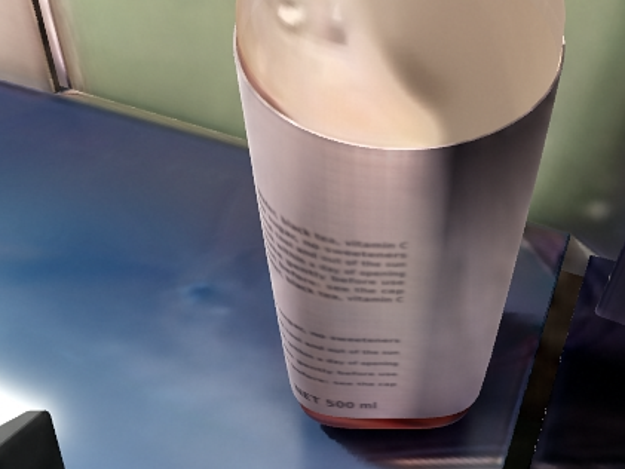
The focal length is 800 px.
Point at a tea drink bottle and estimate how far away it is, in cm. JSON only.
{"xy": [377, 88], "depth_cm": 13.5}
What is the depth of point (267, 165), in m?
0.161
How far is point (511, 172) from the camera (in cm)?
15.7
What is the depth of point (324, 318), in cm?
19.1
